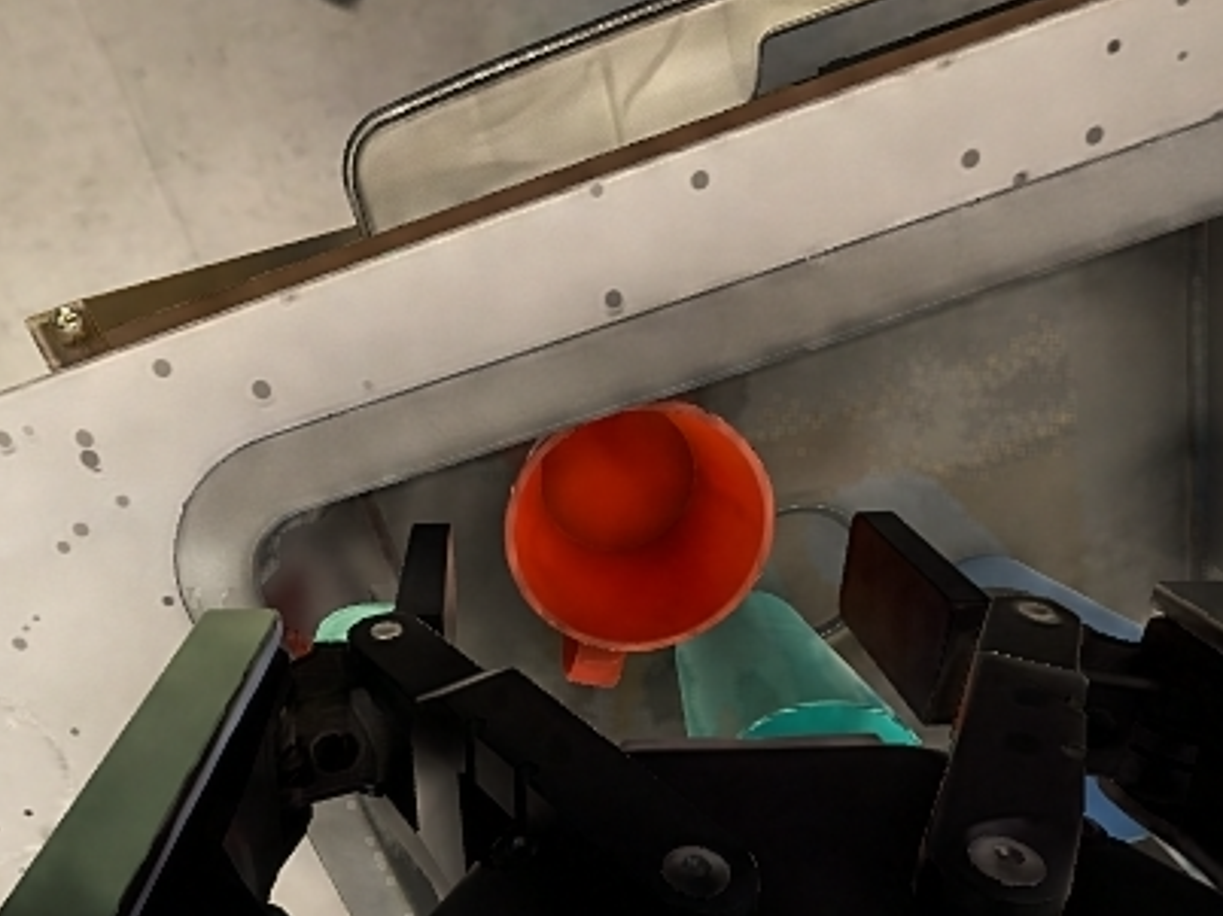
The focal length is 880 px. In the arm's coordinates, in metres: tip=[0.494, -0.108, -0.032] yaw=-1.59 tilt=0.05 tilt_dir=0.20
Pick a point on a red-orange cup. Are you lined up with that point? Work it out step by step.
Red-orange cup: at (673, 485)
Going straight down, the gripper lands at: (607, 454)
Error right in the picture ≈ 0.017 m
Error up in the picture ≈ -0.008 m
Picture right, in the arm's axes = (cos(yaw), sin(yaw)) = (cos(-1.59), sin(-1.59)) = (-0.019, -1.000)
Picture up, in the arm's axes = (-sin(yaw), cos(yaw)) = (1.000, -0.019)
Move = error right × picture right + error up × picture up = 0.017 × (-0.019, -1.000) + (-0.008) × (1.000, -0.019) = (-0.008, -0.017) m
New position = tip + move = (0.494, -0.108) + (-0.008, -0.017) = (0.486, -0.125) m
Length of the move = √((-0.008)² + (-0.017)²) = 0.019 m
Lined up (within 0.02 m)? 0.019 < 0.02, so yes
